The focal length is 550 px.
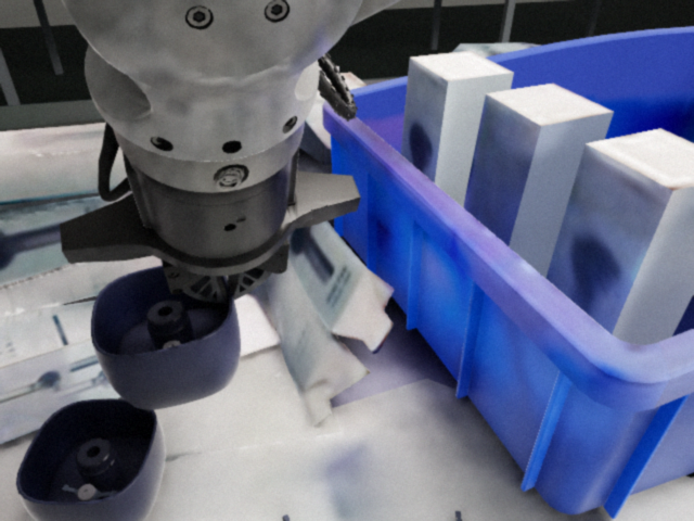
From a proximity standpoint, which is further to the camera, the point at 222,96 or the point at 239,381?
the point at 239,381

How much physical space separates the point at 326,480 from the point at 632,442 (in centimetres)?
21.8

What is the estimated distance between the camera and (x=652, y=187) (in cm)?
32.6

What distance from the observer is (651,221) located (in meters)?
0.33

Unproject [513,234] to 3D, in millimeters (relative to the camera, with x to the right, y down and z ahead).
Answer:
(136, -21, 450)

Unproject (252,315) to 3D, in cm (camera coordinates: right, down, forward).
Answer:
(-9.5, 5.5, 55.1)

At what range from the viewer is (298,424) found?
0.47 m

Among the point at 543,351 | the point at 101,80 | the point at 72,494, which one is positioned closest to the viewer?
the point at 101,80

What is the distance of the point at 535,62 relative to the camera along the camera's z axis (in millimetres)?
644

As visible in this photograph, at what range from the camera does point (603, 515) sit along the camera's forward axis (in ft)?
1.33

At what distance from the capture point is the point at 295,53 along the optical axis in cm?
13.6

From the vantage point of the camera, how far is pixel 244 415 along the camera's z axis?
47.5 cm

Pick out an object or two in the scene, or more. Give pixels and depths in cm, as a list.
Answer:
- flattened carton (356, 297): 44.9 cm

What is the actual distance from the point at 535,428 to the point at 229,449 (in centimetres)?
23.9

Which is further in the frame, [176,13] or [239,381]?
[239,381]

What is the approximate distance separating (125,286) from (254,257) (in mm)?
154

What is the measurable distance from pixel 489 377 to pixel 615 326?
0.352ft

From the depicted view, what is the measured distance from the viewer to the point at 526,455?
0.42 meters
